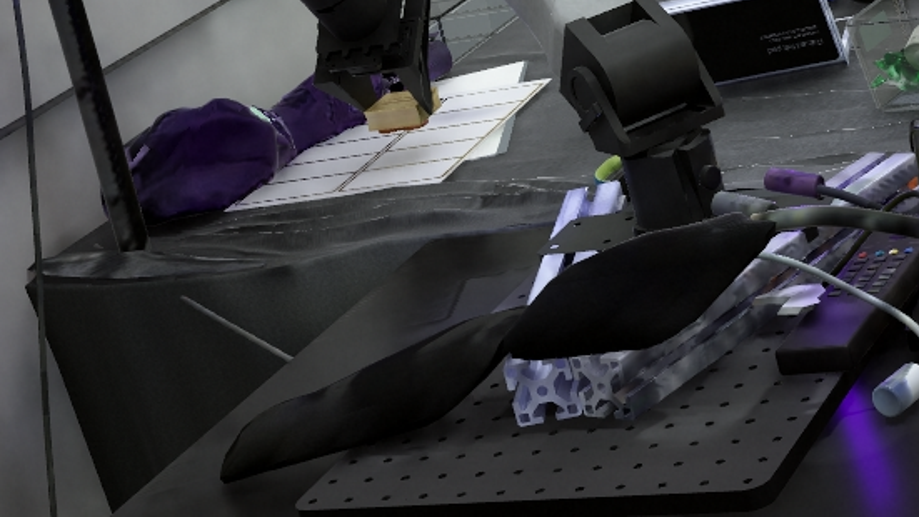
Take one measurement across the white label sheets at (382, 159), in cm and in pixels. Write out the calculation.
Physical size ≈ 26.3 cm
Edge pixels: (249, 208), (516, 111)
Apparent size = √((516 − 249)² + (208 − 111)²) = 284 px
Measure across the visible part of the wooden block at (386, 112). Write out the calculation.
Physical size ≈ 5.4 cm
Edge pixels: (365, 116), (422, 108)
Apparent size = √((422 − 365)² + (116 − 108)²) = 58 px
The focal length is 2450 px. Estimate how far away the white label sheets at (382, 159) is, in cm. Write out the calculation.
Depth = focal length × physical size / apparent size = 2450 × 26.3 / 284 = 226.9 cm
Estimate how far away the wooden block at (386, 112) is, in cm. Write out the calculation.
Depth = focal length × physical size / apparent size = 2450 × 5.4 / 58 = 228.1 cm
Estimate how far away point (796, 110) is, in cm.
203.0
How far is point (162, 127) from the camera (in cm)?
216.8
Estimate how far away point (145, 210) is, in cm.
215.7
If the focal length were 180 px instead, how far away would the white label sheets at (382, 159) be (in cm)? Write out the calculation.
Depth = focal length × physical size / apparent size = 180 × 26.3 / 284 = 16.7 cm
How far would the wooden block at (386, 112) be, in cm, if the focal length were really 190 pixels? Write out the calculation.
Depth = focal length × physical size / apparent size = 190 × 5.4 / 58 = 17.7 cm
